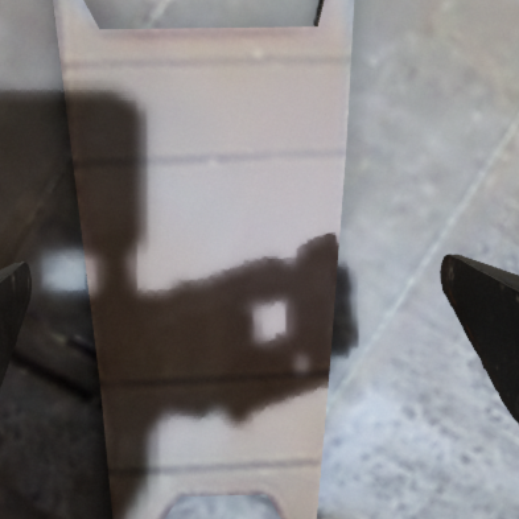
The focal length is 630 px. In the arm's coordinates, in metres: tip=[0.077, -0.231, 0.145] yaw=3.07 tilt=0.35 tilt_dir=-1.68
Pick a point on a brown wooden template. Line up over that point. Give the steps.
Brown wooden template: at (218, 190)
Spot straight below the gripper: (224, 248)
Offset right in the picture ≈ -0.001 m
Offset up in the picture ≈ 0.017 m
Picture right, in the arm's axes = (cos(yaw), sin(yaw)) = (cos(3.07), sin(3.07)) = (-0.997, 0.072)
Picture up, in the arm's axes = (-sin(yaw), cos(yaw)) = (-0.072, -0.997)
Move = offset right · picture right + offset up · picture up = -0.001 · (-0.997, 0.072) + 0.017 · (-0.072, -0.997) = (0.000, -0.017) m
Goal = tip + move = (0.077, -0.231) + (0.000, -0.017) = (0.077, -0.248) m
Length of the move = √(0.000² + (-0.017)²) = 0.017 m
Lined up already (within 0.02 m)? 0.017 < 0.02, so yes
